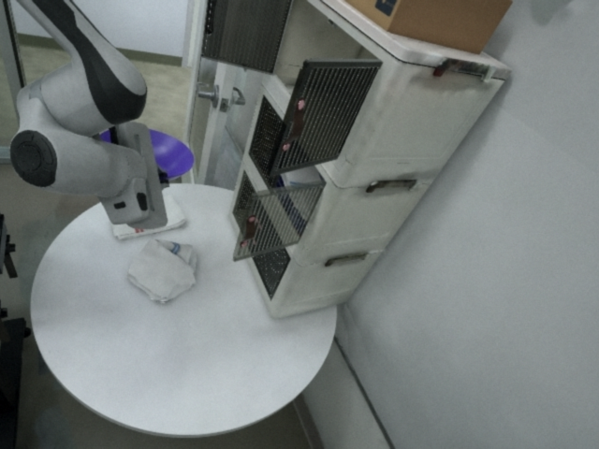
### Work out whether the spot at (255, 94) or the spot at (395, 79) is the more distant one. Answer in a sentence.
The spot at (255, 94) is more distant.

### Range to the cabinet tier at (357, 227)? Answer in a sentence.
Its depth is about 35.3 inches.

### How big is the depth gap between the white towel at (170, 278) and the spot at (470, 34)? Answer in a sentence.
The white towel at (170, 278) sits 14.7 inches further back.

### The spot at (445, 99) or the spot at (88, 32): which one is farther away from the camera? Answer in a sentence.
The spot at (445, 99), it's more distant.

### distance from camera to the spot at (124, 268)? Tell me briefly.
About 40.8 inches from the camera.

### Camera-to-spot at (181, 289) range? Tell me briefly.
About 41.3 inches from the camera.

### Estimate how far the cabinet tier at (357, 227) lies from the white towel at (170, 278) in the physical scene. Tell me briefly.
Around 22.8 inches, point to point.

